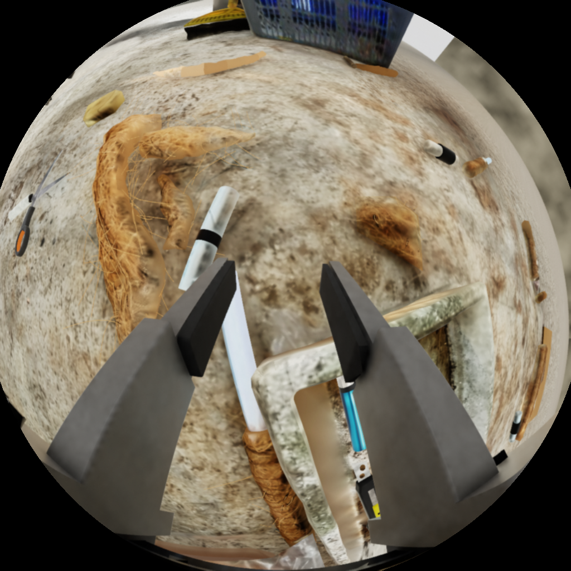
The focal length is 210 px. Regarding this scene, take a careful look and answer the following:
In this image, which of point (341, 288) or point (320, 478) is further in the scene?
point (320, 478)

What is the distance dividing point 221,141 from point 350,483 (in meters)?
0.35

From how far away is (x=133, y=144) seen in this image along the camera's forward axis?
0.13 metres

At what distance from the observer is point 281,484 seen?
4.31 inches

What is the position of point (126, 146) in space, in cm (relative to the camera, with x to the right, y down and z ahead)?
(-13.8, -12.1, 11.4)

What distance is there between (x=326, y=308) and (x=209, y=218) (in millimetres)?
121

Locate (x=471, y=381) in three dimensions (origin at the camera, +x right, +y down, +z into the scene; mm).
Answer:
(196, 101, 139)

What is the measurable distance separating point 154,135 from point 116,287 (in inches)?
5.65

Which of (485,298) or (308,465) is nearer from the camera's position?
(308,465)

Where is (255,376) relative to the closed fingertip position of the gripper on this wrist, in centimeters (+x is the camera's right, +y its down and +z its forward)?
(-1.0, 4.4, 0.6)

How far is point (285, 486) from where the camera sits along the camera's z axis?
11.0 cm

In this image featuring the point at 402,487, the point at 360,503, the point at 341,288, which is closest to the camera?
the point at 402,487

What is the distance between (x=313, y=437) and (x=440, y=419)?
15.3 centimetres

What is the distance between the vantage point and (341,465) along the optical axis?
13.0 centimetres

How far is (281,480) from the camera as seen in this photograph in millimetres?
112

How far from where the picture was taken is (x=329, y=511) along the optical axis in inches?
2.95

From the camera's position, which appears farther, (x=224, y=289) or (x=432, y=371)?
(x=224, y=289)

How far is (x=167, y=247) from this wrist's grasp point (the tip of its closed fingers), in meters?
0.12

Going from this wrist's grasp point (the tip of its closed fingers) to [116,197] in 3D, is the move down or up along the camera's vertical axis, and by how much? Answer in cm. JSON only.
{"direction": "up", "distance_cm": 6.0}

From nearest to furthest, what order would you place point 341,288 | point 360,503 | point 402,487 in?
point 402,487 → point 341,288 → point 360,503

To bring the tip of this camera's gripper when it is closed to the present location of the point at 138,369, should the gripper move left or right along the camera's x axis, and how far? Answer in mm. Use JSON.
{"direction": "left", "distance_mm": 19}

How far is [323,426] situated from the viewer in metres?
0.13

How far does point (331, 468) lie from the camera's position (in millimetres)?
128

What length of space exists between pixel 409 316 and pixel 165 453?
12.6 centimetres

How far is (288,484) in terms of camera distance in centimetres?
11.2

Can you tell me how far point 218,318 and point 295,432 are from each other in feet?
0.23

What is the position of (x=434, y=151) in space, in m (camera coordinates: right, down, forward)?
(0.257, -0.230, 0.240)
